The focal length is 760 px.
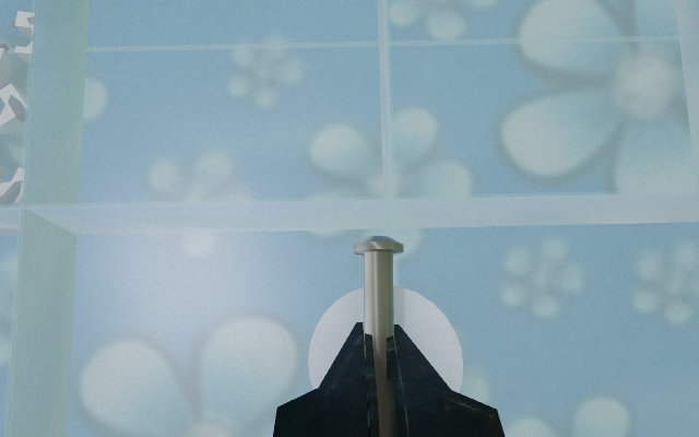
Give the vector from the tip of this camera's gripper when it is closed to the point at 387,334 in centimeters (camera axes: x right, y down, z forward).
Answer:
(0.1, -0.1, -1.2)

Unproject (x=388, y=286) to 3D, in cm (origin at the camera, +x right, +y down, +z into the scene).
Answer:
(0.6, 1.1, 12.0)

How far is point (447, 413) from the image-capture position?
0.09 m

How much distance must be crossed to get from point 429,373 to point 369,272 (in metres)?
0.02

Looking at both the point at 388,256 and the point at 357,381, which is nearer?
the point at 357,381

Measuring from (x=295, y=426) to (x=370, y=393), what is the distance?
1.2cm

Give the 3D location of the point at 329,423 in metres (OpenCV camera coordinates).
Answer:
(-0.002, 0.024, 0.090)

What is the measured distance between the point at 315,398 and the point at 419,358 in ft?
0.07

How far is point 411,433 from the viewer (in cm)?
8.9

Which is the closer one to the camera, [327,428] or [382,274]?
[327,428]

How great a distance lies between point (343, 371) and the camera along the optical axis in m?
0.10

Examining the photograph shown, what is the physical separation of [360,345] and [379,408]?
0.01 meters

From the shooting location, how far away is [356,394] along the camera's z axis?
0.10 meters

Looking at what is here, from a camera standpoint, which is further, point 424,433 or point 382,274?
point 382,274

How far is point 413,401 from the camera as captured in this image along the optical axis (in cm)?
9.5

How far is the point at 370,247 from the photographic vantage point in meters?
0.12

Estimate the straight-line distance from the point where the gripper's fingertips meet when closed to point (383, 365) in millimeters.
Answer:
14

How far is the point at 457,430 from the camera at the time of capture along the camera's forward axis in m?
0.09

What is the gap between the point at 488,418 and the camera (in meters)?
0.09

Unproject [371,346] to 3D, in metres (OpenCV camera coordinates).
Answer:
(0.003, 0.019, 0.113)

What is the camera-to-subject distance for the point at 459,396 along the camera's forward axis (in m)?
0.10
